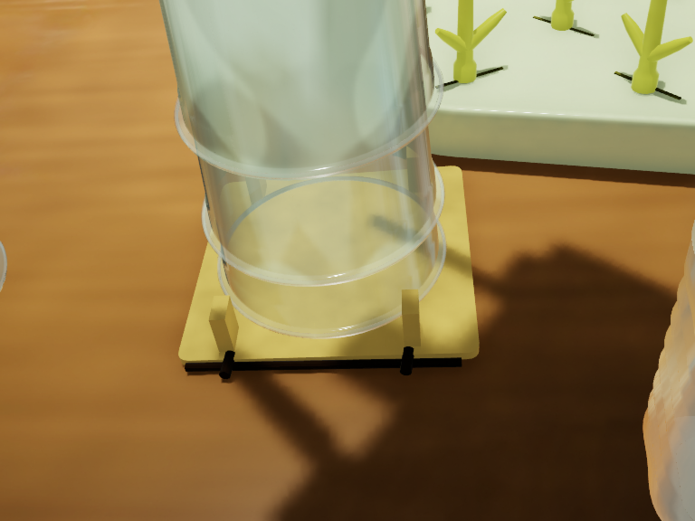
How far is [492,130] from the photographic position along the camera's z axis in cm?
36.2

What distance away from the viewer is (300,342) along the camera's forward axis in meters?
0.31

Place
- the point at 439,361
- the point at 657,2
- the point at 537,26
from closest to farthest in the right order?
the point at 439,361 < the point at 657,2 < the point at 537,26

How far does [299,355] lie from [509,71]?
0.18 meters

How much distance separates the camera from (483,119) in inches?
14.06

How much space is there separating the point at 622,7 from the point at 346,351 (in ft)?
0.81

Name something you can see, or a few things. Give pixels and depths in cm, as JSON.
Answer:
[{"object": "yellow cup holder", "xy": [218, 334], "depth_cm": 30.0}]

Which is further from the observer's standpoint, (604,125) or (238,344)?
(604,125)

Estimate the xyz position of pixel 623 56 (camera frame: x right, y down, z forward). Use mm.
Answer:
(131, -97, 386)

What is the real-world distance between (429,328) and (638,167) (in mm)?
131

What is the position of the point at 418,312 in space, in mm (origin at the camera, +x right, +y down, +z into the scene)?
(25, 18, 287)

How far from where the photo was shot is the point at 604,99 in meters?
0.37

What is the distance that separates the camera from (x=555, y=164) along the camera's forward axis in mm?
371

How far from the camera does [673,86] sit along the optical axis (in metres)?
0.37

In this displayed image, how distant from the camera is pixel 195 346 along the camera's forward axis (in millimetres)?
310

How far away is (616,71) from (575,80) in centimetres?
1.9

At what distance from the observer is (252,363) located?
0.30 m

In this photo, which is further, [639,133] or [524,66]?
[524,66]
